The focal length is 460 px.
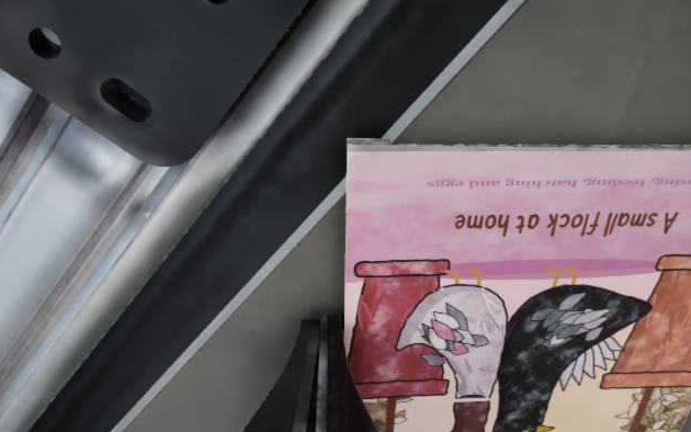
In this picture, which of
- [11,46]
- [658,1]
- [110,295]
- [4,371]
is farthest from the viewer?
[4,371]

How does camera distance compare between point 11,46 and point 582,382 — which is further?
point 582,382

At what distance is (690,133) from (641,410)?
0.102 m

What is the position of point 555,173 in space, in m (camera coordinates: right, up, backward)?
(0.057, 0.011, -0.124)

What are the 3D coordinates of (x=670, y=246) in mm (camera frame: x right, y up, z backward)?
(97, -9, -137)

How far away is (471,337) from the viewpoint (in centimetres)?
14.7

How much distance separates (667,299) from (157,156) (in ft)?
0.510

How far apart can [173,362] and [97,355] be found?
2.7 centimetres

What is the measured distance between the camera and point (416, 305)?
14.0cm

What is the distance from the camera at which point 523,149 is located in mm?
125

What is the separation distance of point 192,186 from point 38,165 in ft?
0.132

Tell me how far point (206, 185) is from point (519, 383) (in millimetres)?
122

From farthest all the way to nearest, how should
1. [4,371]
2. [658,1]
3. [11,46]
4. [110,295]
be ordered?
[4,371], [110,295], [658,1], [11,46]

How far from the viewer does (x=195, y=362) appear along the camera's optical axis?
154mm

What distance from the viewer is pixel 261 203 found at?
143 millimetres

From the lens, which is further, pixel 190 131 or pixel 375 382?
pixel 375 382

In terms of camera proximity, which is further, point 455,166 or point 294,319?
point 294,319

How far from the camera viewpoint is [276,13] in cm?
9.1

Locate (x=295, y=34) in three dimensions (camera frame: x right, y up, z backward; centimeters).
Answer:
(-1.2, 4.4, -11.1)

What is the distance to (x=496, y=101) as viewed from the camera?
12.1cm

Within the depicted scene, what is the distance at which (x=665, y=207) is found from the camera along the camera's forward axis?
13.1 cm

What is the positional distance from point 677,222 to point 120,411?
20.3cm

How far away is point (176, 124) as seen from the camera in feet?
0.326
